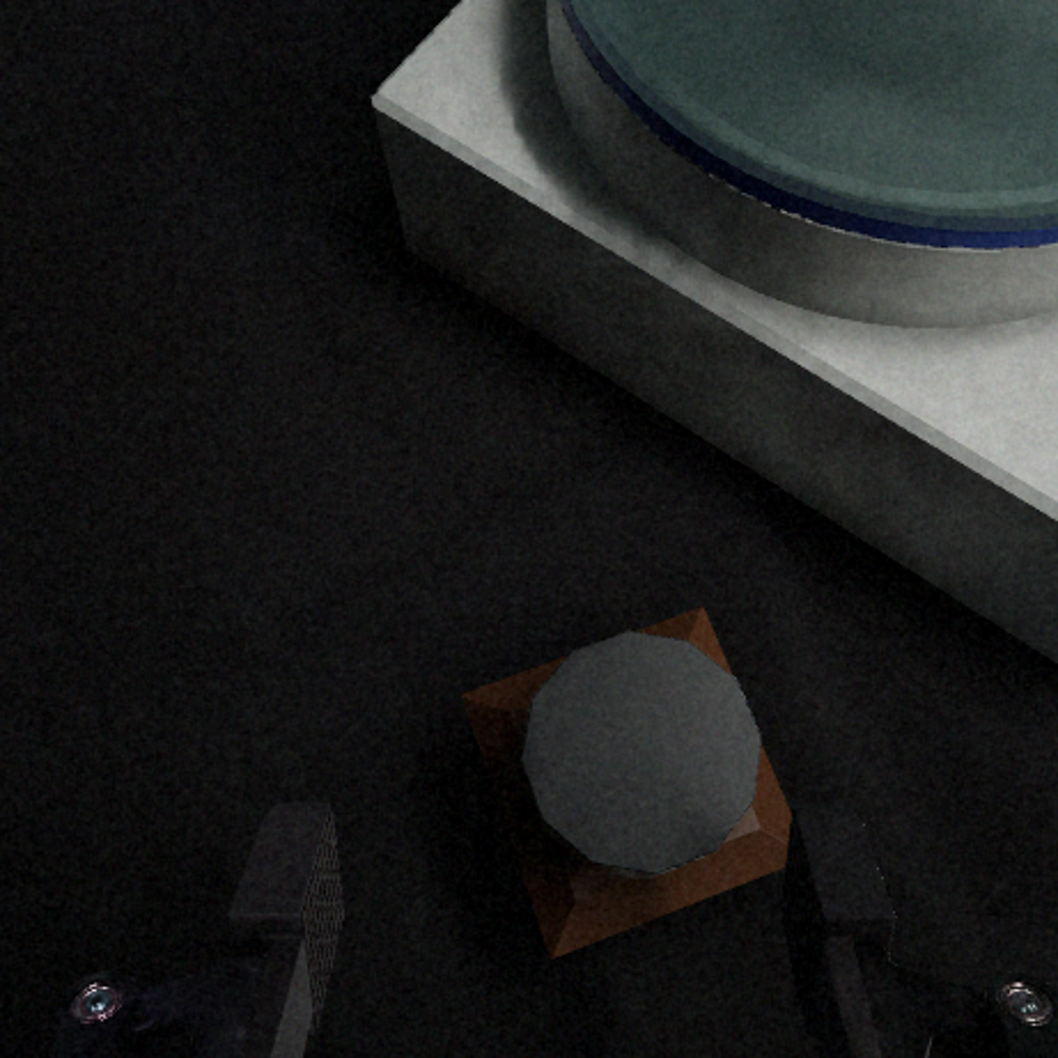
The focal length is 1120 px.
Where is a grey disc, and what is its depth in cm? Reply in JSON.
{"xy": [652, 744], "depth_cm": 16.3}
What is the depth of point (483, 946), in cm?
21.7
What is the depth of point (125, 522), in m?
0.25
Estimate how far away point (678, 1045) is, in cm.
21.1
